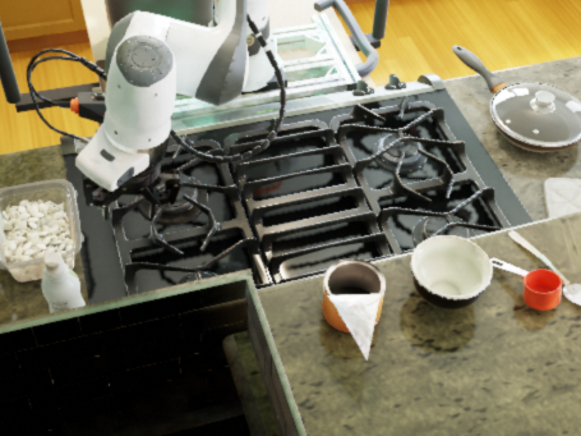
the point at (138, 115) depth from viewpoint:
1.06 m
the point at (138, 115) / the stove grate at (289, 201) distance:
0.46 m
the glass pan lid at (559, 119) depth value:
1.63 m
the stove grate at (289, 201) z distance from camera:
1.46 m
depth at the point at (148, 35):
1.06 m
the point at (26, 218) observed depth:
1.45 m
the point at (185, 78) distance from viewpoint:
1.12 m
